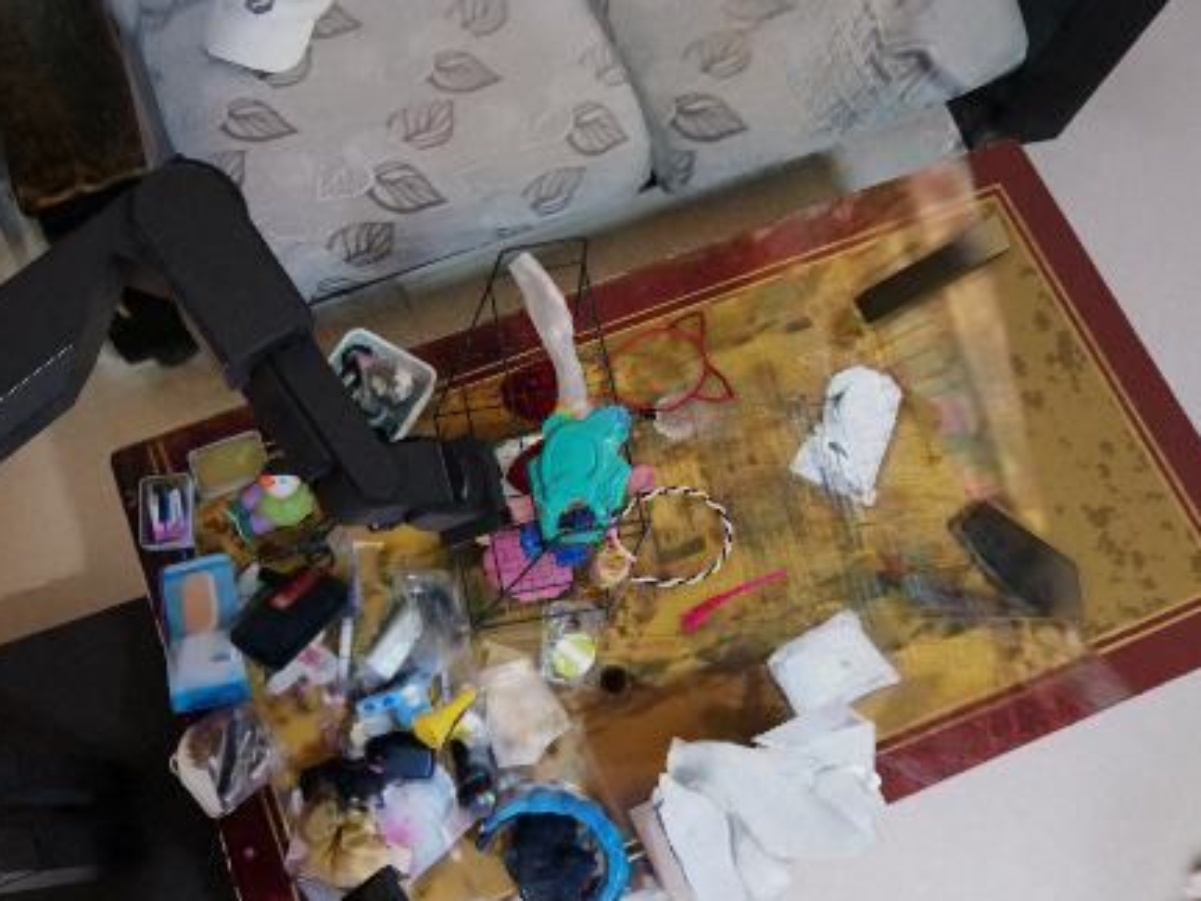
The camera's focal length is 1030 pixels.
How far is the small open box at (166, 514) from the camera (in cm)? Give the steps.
Real span ≈ 9.8 cm
Edge pixels: (166, 475), (166, 547)
Span in pixels = 547 - 475 = 72 px
Depth = focal length × real span / span in pixels = 1030 × 9.8 / 72 = 140.2 cm
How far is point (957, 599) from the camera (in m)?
1.31
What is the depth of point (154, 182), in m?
0.82
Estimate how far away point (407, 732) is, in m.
1.25
